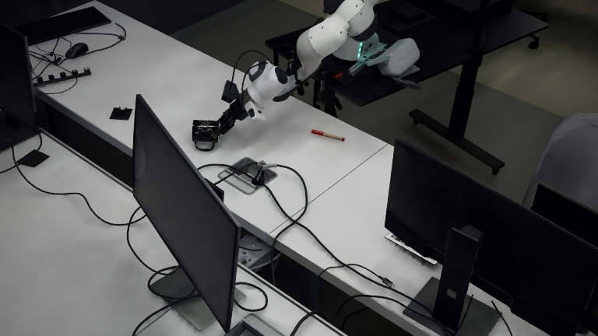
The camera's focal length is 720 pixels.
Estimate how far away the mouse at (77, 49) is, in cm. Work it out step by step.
Actual size ≈ 10.9 cm
Endpoints: (65, 56), (87, 44)
Size in pixels = sqrt((87 - 65)^2 + (56 - 44)^2) = 25 px
Depth = focal length * actual size / size in pixels = 720 * 10.9 / 25 = 313.9 cm
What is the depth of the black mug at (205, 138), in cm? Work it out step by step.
Actual size ≈ 11.5 cm
Endpoints: (205, 120), (205, 151)
Size in pixels = 151 - 120 = 31 px
Depth = focal length * actual size / size in pixels = 720 * 11.5 / 31 = 267.1 cm
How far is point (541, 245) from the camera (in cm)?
170.7
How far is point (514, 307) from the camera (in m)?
1.88
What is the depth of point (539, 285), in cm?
176.9
